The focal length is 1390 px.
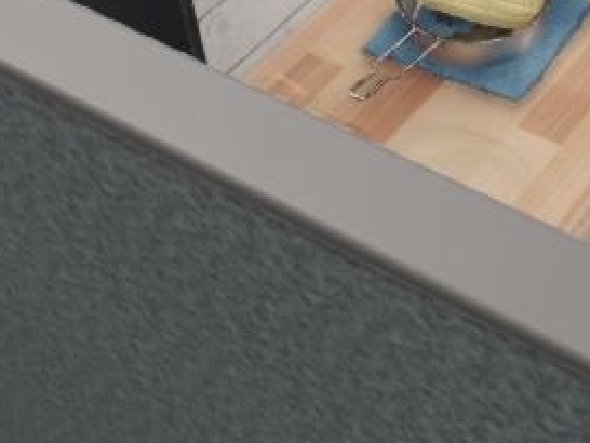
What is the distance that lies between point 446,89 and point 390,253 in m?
0.400

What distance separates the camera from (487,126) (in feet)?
2.725

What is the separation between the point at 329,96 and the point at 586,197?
0.180 m

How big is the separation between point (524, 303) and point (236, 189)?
0.383 feet

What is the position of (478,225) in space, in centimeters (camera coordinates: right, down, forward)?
(6.3, 0.2, 47.4)

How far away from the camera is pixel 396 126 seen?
0.842 metres

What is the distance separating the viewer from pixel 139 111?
53.6 cm

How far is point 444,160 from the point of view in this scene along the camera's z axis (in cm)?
81.7

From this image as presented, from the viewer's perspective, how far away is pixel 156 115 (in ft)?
1.748

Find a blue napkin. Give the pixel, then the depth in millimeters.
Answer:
(562, 20), 873 millimeters

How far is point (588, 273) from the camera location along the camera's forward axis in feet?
1.487

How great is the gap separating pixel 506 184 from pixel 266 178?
0.323 meters

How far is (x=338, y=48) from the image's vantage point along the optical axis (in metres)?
0.895

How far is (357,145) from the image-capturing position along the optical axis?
0.507m

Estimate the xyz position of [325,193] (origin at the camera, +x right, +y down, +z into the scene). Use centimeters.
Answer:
(1.1, -1.0, 49.4)
